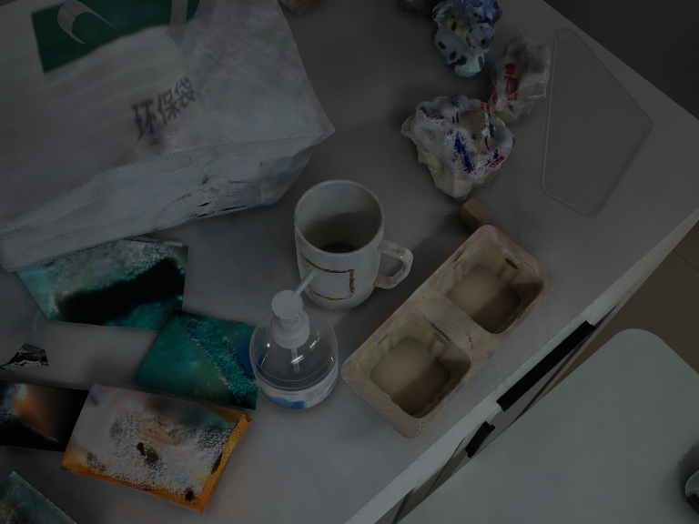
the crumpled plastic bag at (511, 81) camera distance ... 32 in
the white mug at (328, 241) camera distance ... 29 in
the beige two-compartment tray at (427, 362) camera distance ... 27 in
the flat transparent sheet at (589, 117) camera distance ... 33 in
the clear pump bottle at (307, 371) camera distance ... 24 in
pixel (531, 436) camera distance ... 39 in
